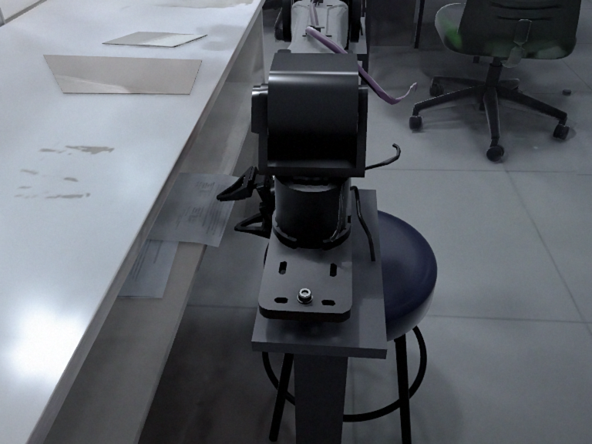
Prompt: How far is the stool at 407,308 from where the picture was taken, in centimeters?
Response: Around 81.1 centimeters

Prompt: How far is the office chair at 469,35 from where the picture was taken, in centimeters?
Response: Around 177.6 centimeters

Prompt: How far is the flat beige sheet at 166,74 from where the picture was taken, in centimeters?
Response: Around 81.1 centimeters

